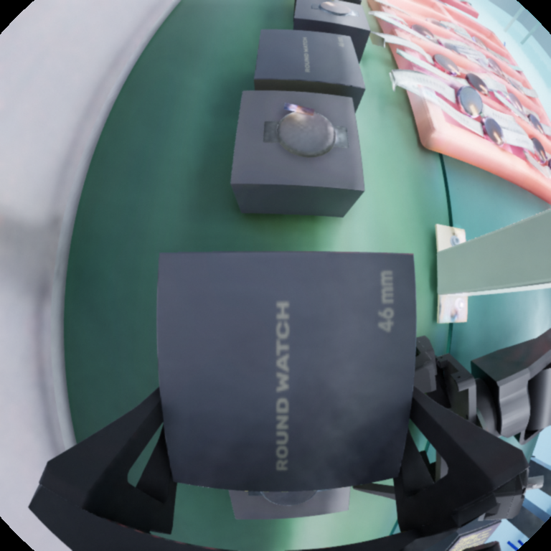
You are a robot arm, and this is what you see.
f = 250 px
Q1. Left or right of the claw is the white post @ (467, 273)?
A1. right

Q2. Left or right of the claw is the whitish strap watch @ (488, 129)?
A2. right

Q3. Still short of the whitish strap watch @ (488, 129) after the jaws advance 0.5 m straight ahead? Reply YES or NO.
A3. NO

